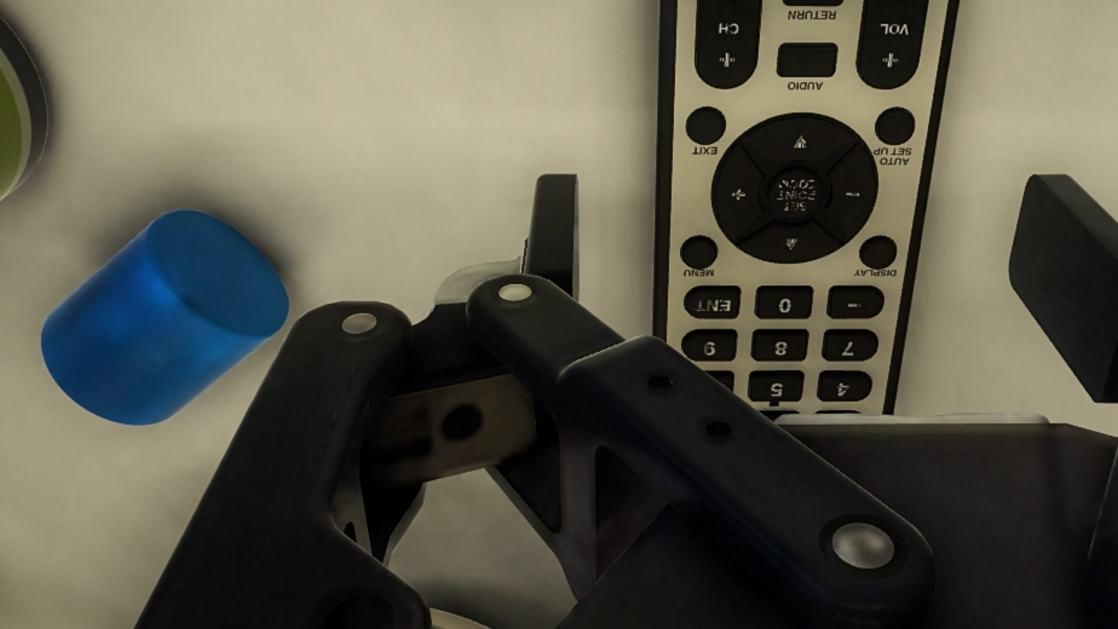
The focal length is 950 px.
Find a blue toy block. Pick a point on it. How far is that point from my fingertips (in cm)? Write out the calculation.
Where the fingertips would meet: at (791, 198), depth ≈ 17.5 cm
Blue toy block: at (185, 271), depth ≈ 17.5 cm
Ahead = object depth − fingertip depth = 17.5 − 17.5 = 0.0 cm
Right of the fingertips ≈ -11.1 cm
Down from the fingertips ≈ 1.3 cm
Straight-line distance = √(ahead² + right² + down²) = √(0.0² + (-11.1)² + 1.3²) = 11.2 cm
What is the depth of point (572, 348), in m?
0.107
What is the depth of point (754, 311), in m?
0.183
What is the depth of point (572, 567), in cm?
11.0
